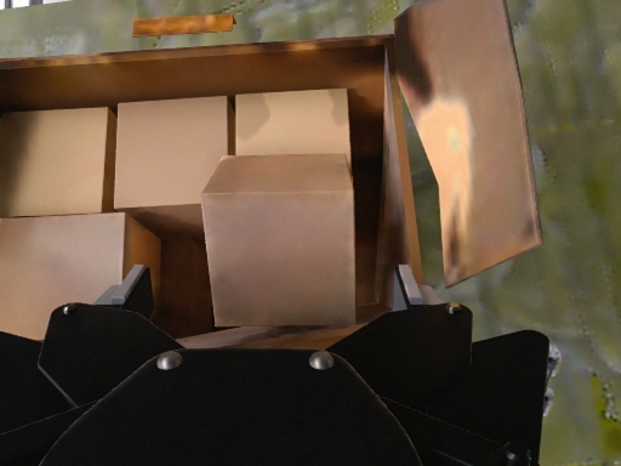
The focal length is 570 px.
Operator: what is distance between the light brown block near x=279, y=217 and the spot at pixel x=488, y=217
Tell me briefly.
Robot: About 7.6 cm apart.
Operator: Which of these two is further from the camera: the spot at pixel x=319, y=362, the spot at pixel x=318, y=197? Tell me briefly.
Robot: The spot at pixel x=318, y=197 is deeper.
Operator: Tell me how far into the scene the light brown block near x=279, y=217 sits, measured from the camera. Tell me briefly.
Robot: Roughly 21.6 cm.
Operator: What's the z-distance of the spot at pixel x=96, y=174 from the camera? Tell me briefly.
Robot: That's 28.1 cm.
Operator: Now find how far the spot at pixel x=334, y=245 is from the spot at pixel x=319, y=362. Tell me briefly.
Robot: About 10.3 cm apart.
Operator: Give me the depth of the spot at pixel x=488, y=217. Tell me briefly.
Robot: 20.7 cm.
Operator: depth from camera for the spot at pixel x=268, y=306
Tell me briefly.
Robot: Depth: 22.9 cm.
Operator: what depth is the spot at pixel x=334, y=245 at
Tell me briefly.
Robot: 21.9 cm.
